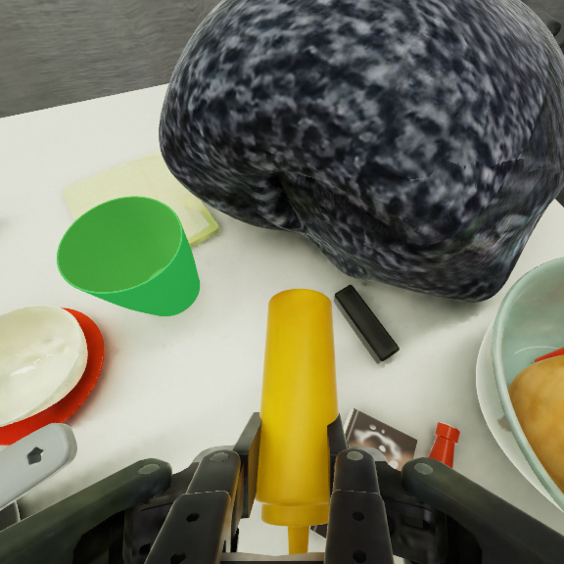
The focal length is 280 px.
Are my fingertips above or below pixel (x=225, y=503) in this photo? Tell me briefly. The fingertips appear above pixel (x=225, y=503) in the photo.
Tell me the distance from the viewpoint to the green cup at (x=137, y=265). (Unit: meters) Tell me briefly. 0.246 metres, roughly.
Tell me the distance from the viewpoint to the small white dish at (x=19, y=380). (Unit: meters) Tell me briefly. 0.211 metres, roughly.
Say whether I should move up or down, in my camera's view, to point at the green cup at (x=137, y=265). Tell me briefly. In the picture, up.
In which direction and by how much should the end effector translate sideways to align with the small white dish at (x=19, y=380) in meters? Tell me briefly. Roughly 0.211 metres to the left.
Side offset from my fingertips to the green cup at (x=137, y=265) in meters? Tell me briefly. 0.144 metres to the left to line up with the green cup at (x=137, y=265).
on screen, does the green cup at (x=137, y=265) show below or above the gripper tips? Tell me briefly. In the photo, the green cup at (x=137, y=265) is above the gripper tips.
